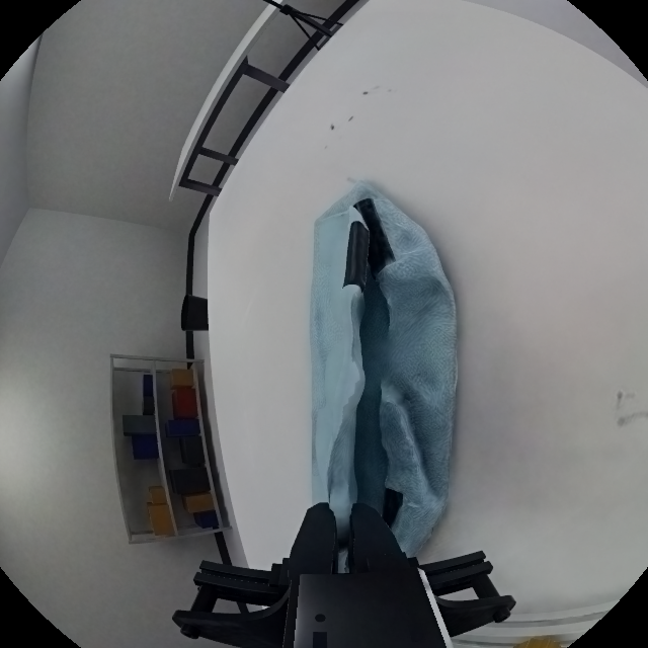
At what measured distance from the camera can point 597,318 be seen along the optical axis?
0.256 ft

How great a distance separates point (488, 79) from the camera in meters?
0.11

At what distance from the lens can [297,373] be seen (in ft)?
0.78

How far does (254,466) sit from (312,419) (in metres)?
0.14

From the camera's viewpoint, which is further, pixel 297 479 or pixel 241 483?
pixel 241 483

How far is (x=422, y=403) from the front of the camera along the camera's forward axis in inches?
5.22

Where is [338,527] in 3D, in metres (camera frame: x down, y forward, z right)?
(0.080, 0.090, 0.006)

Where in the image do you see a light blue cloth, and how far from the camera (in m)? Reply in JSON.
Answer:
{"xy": [362, 447], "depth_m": 0.167}

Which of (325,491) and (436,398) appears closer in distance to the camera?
(436,398)

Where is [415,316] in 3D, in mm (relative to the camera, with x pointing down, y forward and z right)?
(-4, 148, 50)

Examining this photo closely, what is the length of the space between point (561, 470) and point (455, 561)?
66 mm

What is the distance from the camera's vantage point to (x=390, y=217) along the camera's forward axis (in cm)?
15.4

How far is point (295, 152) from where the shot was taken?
0.29 m

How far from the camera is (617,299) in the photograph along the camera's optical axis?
0.07 m

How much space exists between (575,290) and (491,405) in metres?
0.07

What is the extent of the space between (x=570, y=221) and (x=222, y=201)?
1.788ft

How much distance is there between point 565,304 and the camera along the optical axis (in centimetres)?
9.1

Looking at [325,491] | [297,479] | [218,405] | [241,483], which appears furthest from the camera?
[218,405]
